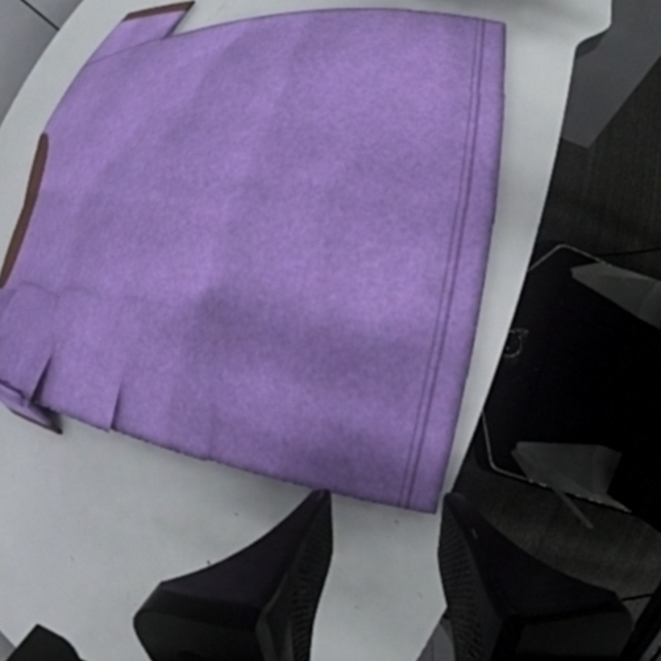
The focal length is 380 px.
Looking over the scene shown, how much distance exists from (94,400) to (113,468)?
0.164 ft

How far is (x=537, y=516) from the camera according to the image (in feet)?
2.522

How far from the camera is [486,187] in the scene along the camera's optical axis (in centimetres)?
17.1

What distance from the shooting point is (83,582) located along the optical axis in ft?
0.722

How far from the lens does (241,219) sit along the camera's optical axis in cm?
19.8

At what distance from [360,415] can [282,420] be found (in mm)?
39

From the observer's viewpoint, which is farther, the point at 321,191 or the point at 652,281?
the point at 652,281

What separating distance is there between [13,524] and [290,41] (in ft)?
1.507

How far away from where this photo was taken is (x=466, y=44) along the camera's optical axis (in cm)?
18.0

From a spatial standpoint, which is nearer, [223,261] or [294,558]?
[294,558]

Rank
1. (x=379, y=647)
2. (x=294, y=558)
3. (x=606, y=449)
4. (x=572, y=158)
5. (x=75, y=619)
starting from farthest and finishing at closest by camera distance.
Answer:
(x=572, y=158), (x=606, y=449), (x=75, y=619), (x=379, y=647), (x=294, y=558)

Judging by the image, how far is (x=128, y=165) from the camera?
224 millimetres

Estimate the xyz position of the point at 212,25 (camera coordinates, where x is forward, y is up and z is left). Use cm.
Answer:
(22.5, 23.9, 10.0)

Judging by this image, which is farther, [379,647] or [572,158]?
[572,158]

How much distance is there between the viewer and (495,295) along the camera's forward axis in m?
0.171

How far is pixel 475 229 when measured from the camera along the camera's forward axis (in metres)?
0.171

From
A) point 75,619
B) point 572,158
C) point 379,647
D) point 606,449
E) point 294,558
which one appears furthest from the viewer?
point 572,158

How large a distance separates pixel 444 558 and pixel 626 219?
1.082 meters

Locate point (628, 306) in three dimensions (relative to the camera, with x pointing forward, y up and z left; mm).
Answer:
(539, 61, -532)

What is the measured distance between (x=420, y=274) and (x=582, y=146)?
1035 mm

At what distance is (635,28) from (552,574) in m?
0.850

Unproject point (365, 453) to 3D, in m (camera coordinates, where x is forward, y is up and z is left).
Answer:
(0.174, -0.058, -0.016)

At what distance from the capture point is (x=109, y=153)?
231 mm
